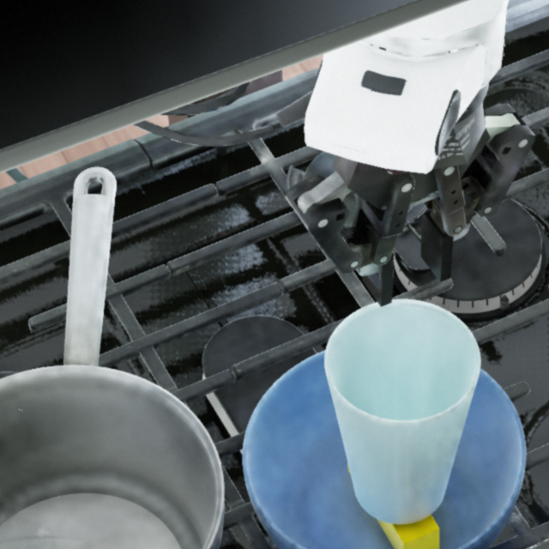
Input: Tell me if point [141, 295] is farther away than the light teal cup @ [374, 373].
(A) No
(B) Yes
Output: (B)
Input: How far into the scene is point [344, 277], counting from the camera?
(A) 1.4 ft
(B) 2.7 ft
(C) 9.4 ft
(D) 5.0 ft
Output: (D)
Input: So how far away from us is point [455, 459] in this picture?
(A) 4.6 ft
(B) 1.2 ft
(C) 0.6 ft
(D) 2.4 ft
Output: (A)
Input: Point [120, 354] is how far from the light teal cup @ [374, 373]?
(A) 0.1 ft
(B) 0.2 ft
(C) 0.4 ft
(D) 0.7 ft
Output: (D)
